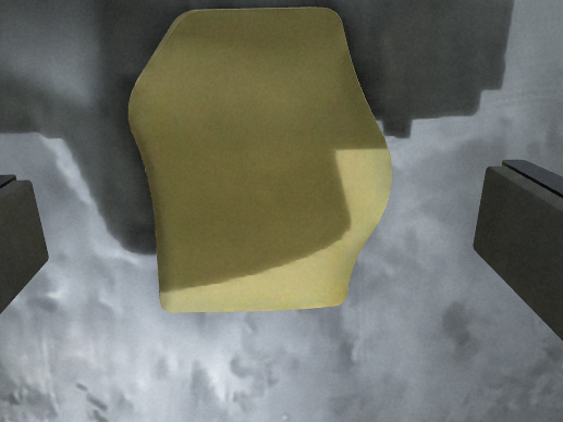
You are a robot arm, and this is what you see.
- depth to the yellow cheese block (millimetres): 120
- width of the yellow cheese block in scene (millimetres): 67
